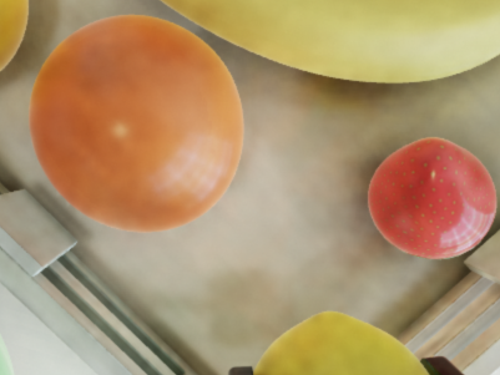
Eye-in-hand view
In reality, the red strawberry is 4.4cm wide.
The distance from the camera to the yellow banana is 18.2cm.
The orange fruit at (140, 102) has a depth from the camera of 15.5cm.
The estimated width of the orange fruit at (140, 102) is 6.5cm.
